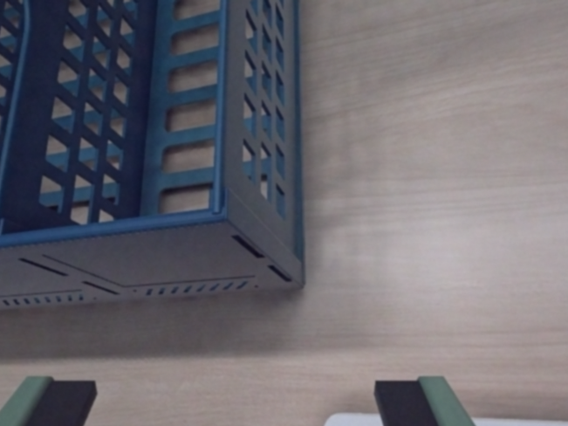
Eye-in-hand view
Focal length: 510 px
In the direction the gripper is pointing, how far off is point (3, 22)? Report lengths in inches. 9.7
In the left-right direction, how far is point (67, 264) from the fingers? Report lengths in inches. Positive means right. -2.6
Whether point (3, 22) is to the gripper's right. (yes/no) No
Up or down in my own frame, to aim at point (3, 22)? up
1.8 inches forward along the gripper axis — would that still leave it short of point (67, 264)? (yes/no) Yes
